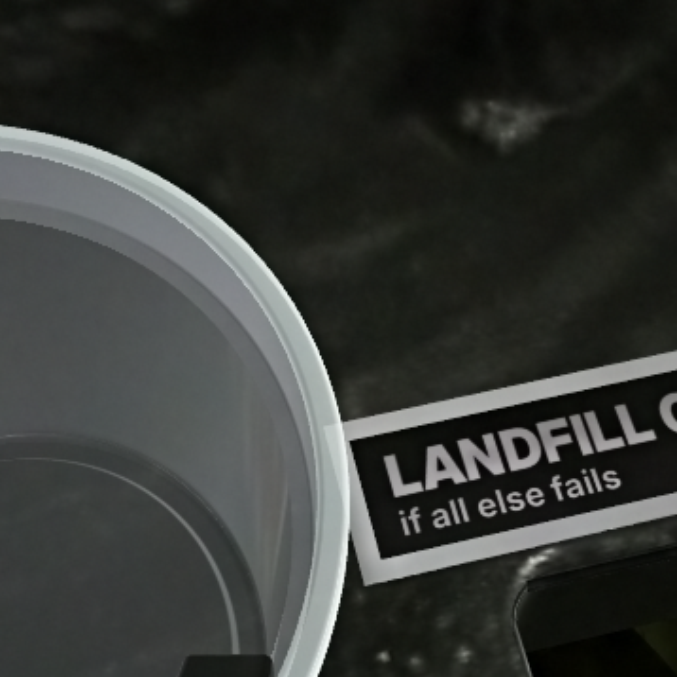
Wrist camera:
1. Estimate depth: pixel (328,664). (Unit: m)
The depth is 0.224 metres.
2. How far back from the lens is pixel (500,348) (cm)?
I'd say 25.5 centimetres.
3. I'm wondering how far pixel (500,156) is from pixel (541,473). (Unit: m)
roughly 0.075 metres
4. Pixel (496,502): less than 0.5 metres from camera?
Yep
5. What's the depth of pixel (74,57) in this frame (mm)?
Maybe 292 millimetres.
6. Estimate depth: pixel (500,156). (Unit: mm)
Depth: 279 millimetres.
